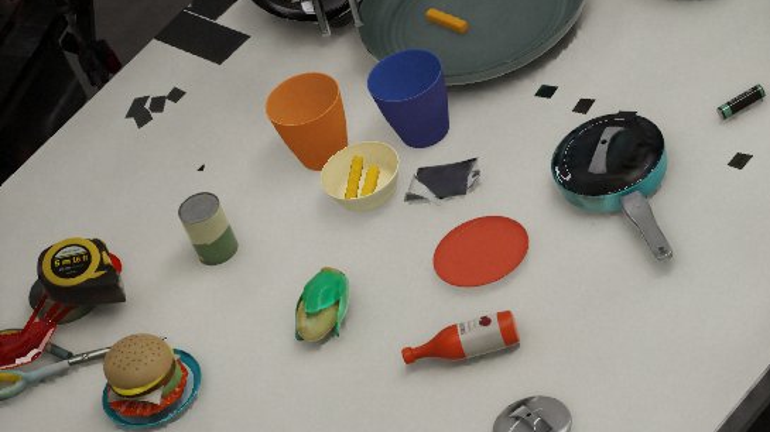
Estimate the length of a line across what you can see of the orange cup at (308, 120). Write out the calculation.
Physical span ≈ 7.2 cm
Edges: (282, 138), (341, 99)
Span in the image = √((341 − 282)² + (138 − 99)²) = 71 px
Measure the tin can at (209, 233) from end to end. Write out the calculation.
Physical span ≈ 7.4 cm
Edges: (192, 195), (223, 262)
Span in the image = √((223 − 192)² + (262 − 195)²) = 74 px
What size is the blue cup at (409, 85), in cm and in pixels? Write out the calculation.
Physical span ≈ 10.0 cm
Edges: (393, 53), (437, 142)
Span in the image = √((437 − 393)² + (142 − 53)²) = 99 px
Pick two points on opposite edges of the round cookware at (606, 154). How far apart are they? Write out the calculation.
Physical span ≈ 10.9 cm
Edges: (555, 172), (662, 136)
Span in the image = √((662 − 555)² + (172 − 136)²) = 113 px
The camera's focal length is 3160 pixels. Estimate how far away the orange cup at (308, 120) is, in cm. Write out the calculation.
Depth = focal length × physical span / span in the image = 3160 × 7.2 / 71 = 320.5 cm
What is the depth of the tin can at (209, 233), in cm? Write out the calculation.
Depth = focal length × physical span / span in the image = 3160 × 7.4 / 74 = 316.0 cm
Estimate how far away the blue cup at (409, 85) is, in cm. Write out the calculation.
Depth = focal length × physical span / span in the image = 3160 × 10.0 / 99 = 319.2 cm
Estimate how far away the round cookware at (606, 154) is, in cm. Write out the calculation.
Depth = focal length × physical span / span in the image = 3160 × 10.9 / 113 = 304.8 cm
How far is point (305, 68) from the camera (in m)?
3.348
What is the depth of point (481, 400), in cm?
292.3
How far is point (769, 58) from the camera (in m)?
3.159
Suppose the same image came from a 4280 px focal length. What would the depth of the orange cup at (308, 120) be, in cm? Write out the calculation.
Depth = focal length × physical span / span in the image = 4280 × 7.2 / 71 = 434.0 cm
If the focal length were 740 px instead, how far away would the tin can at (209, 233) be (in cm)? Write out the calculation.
Depth = focal length × physical span / span in the image = 740 × 7.4 / 74 = 74.0 cm
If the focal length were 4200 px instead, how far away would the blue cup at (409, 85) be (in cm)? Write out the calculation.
Depth = focal length × physical span / span in the image = 4200 × 10.0 / 99 = 424.2 cm
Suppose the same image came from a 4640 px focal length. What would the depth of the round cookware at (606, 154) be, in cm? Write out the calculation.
Depth = focal length × physical span / span in the image = 4640 × 10.9 / 113 = 447.6 cm
